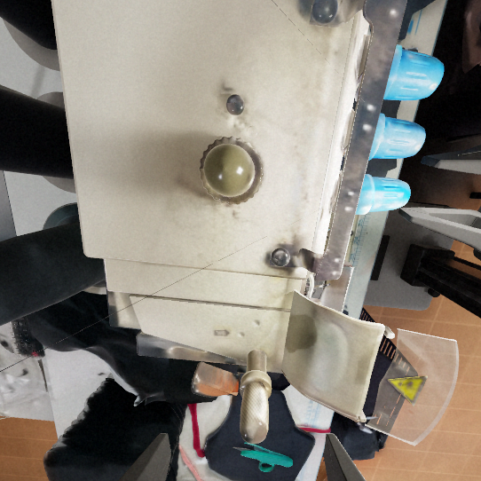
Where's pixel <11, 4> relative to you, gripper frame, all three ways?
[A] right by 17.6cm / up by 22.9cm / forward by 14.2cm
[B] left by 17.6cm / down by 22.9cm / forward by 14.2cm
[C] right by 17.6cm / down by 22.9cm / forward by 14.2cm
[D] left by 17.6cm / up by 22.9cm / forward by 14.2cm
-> D
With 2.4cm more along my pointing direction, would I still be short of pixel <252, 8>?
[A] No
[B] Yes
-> B
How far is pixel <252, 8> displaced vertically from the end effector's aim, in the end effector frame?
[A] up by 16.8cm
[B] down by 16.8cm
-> A
